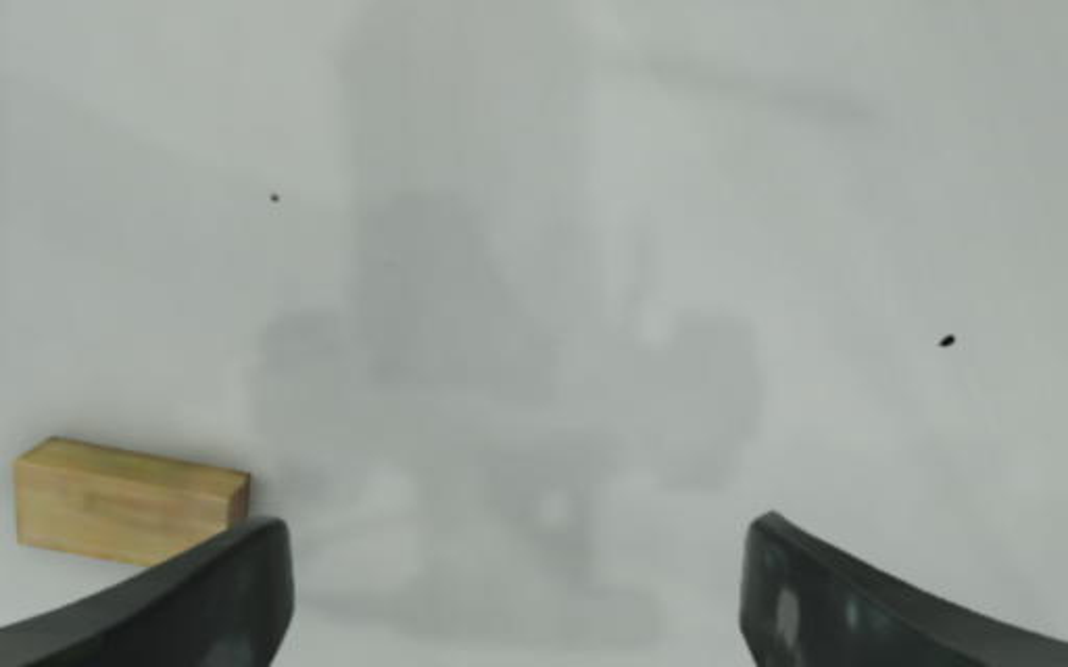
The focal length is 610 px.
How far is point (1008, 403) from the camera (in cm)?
18.0
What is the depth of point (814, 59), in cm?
15.1
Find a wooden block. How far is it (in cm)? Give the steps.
Location: (174, 495)
Endpoints: (117, 562), (137, 452)
Size in pixels = √((137 − 117)² + (562 − 452)²) = 112 px
True size ≈ 3.3 cm
Distance from the camera = focal length × true size ÷ size in pixels = 610 × 3.3 ÷ 112 = 18.0 cm
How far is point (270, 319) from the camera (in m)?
0.173
